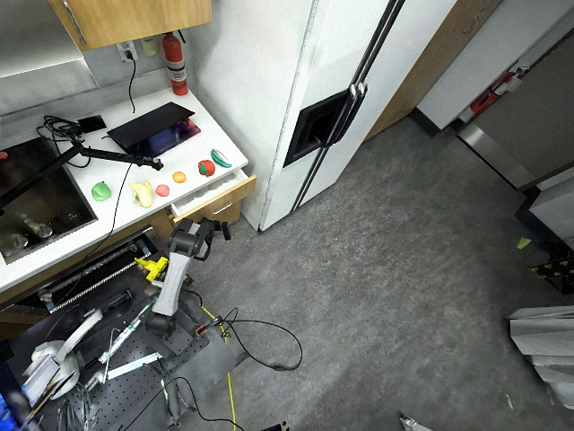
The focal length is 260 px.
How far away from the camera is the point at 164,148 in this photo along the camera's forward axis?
1211 mm

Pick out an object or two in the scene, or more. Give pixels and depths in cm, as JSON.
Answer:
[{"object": "freezer door", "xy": [317, 108], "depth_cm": 99.2}, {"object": "fire extinguisher", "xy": [178, 83], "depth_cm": 131.8}, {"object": "white headset", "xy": [48, 361], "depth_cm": 82.9}]

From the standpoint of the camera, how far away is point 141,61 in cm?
121.6

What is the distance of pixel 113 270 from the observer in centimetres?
127.6

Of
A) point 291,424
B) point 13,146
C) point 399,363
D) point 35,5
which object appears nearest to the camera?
point 35,5

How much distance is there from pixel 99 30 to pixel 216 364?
3.891 feet

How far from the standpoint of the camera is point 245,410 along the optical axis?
1.583 meters

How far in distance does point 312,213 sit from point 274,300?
0.813 metres

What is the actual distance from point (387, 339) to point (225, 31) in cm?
215.9

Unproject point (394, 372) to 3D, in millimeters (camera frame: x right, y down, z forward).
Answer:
(779, 1137, 1857)

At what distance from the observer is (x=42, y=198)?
1017mm

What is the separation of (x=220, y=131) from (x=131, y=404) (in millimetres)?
1213

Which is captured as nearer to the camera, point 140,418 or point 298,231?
point 140,418

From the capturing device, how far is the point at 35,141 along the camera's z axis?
43.63 inches

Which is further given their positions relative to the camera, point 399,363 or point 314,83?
point 399,363

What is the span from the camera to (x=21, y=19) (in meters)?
0.502

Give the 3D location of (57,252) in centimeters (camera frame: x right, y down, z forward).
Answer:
(-85.5, 13.9, 95.3)

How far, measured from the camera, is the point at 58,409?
850 mm
